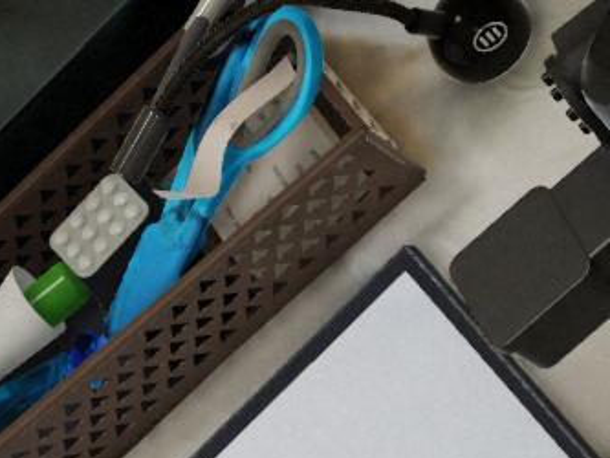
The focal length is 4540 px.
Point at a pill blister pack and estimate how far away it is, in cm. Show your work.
Location: (107, 202)
Edge pixels: (64, 260), (134, 190)
Apparent size = sqrt((134 - 64)**2 + (260 - 190)**2) = 99 px
Actual size ~ 4.4 cm
Depth = focal length * actual size / apparent size = 4540 * 4.4 / 99 = 201.8 cm
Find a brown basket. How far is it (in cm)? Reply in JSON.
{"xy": [380, 185], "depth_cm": 195.1}
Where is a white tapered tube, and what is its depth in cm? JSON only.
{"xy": [4, 341], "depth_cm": 199.5}
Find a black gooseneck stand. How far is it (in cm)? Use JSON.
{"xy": [491, 28], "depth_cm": 195.1}
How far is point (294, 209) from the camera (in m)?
1.97
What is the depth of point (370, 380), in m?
1.92
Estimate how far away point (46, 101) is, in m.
1.99
